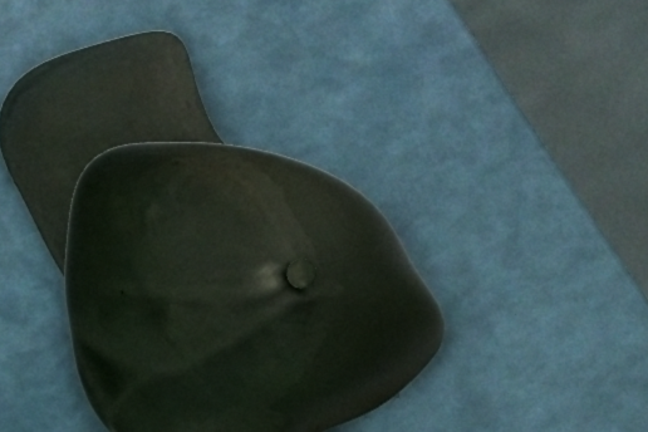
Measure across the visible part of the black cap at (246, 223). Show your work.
Actual span ~ 17.3 cm
Edges: (64, 287), (353, 187)
Apparent span = sqrt((353 - 64)**2 + (287 - 187)**2) = 306 px
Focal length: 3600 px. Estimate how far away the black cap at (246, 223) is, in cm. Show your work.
Distance = focal length * actual span / apparent span = 3600 * 17.3 / 306 = 203.5 cm
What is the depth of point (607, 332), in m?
2.05
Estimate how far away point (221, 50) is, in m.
2.09
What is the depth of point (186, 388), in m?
1.97
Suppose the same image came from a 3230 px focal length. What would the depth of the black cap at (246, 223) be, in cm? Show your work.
Distance = focal length * actual span / apparent span = 3230 * 17.3 / 306 = 182.6 cm
